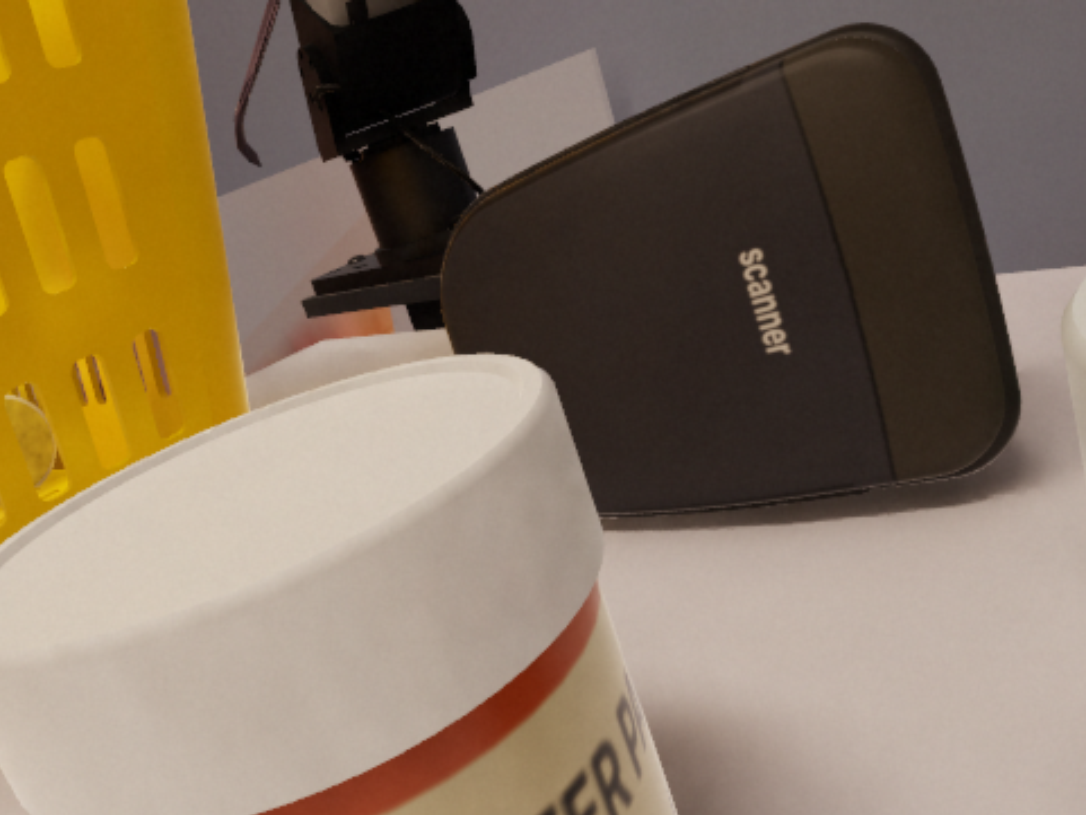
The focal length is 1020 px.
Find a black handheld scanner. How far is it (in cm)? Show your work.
Location: (854, 355)
Edge pixels: (664, 101), (779, 505)
Size in pixels = √((779 - 664)² + (505 - 101)²) = 420 px
Real size ≈ 6.8 cm
Depth = focal length · real size / size in pixels = 1020 · 6.8 / 420 = 16.5 cm
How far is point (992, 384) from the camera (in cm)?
14.8
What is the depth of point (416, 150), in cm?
54.6
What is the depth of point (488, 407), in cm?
8.4
